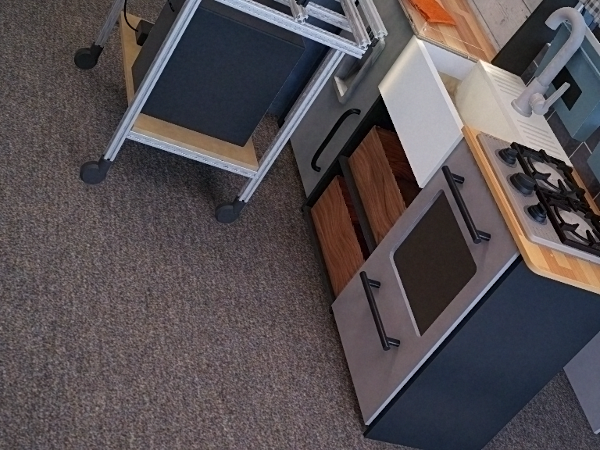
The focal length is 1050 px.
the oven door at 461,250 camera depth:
1.9 m.
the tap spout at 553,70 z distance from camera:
2.1 m.
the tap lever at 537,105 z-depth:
2.1 m.
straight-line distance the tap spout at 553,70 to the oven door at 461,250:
0.5 m.
